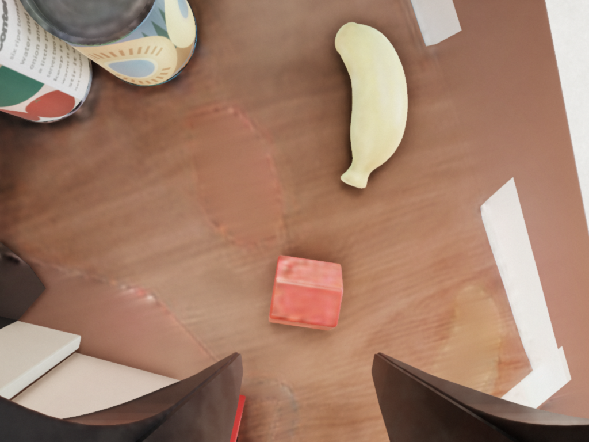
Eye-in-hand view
How far does the yellow banana at column 386, row 89 lie from the point of view of this shot (cm)? Answer in a sentence.
=> The yellow banana at column 386, row 89 appears at a camera distance of 17.2 cm.
please estimate depth for the red block at column 297, row 281
I need it in cm. Answer in a sentence.
=> The distance between the lens and the red block at column 297, row 281 is 17.1 cm.
Could you work out the distance between pixel column 310, row 281 and pixel column 279, row 180 (cm)? Answer in a sentence.
=> As the crow flies, pixel column 310, row 281 to pixel column 279, row 180 is 6.9 cm.
how far away is pixel column 252, row 386 from the camera in this shot
I need it in cm. Answer in a sentence.
=> As far as I can tell, pixel column 252, row 386 is 21.4 cm from the camera.
